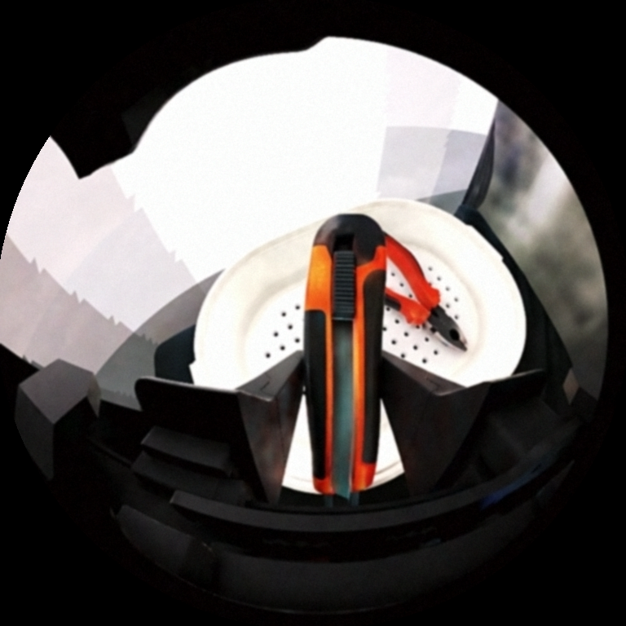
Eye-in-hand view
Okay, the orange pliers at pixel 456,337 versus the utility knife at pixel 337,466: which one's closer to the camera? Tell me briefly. The utility knife is the nearer one.
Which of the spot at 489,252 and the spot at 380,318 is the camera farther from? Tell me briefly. The spot at 489,252 is further away.
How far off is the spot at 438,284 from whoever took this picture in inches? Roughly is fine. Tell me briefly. 9 inches.
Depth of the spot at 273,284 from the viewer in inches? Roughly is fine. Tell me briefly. Looks like 9 inches.
